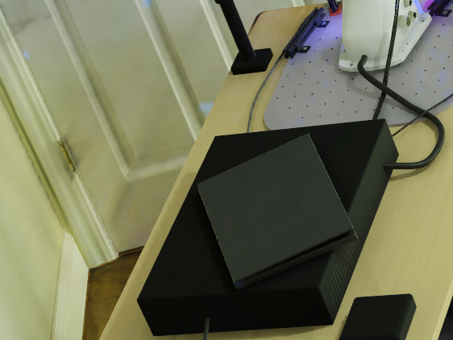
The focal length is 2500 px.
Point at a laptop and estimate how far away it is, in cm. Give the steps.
Location: (244, 207)
Edge pixels: (216, 236), (333, 186)
Size in pixels = √((333 − 216)² + (236 − 186)²) = 127 px
Physical size ≈ 22.9 cm
Depth = focal length × physical size ÷ size in pixels = 2500 × 22.9 ÷ 127 = 450.8 cm
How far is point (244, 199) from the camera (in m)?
4.533
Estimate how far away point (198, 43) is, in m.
5.917
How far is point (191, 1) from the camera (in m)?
5.850
